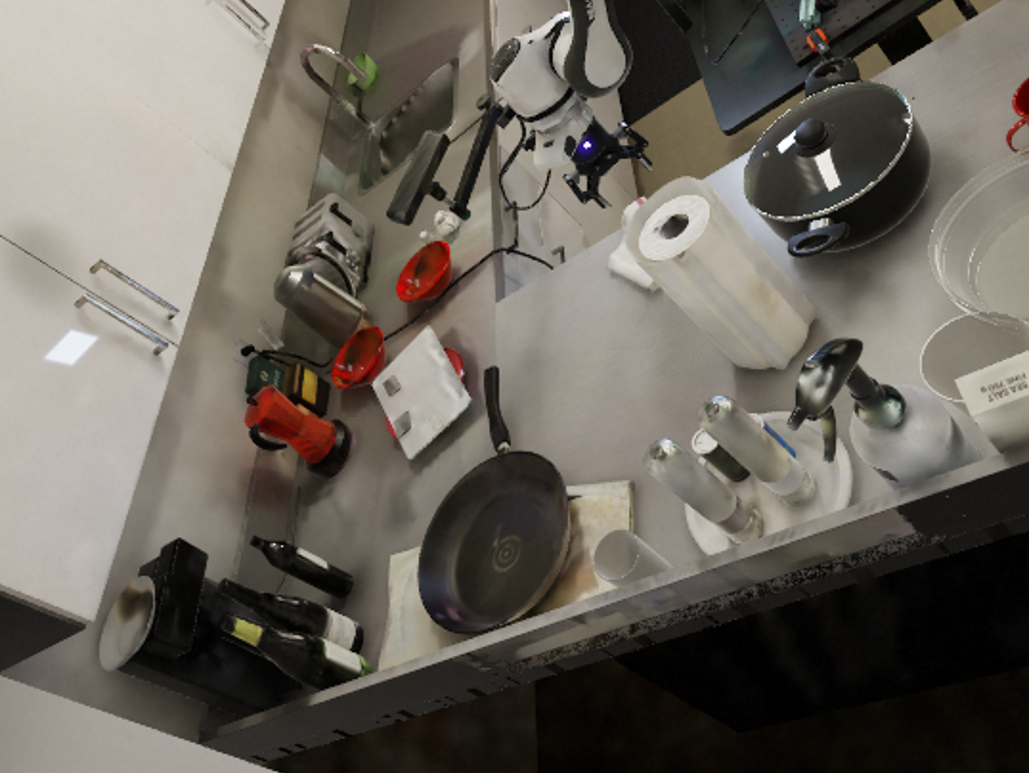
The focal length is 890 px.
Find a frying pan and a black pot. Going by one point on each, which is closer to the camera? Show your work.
Frying pan: at (479, 576), depth ≈ 147.3 cm
Black pot: at (917, 171), depth ≈ 122.1 cm
Compare the depths: 122.1 < 147.3
Answer: black pot
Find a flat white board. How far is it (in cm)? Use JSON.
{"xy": [410, 383], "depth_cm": 188.4}
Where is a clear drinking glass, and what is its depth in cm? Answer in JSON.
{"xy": [614, 561], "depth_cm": 120.7}
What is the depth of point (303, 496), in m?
2.01
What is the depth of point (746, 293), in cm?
119.4
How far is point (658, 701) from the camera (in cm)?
215.1
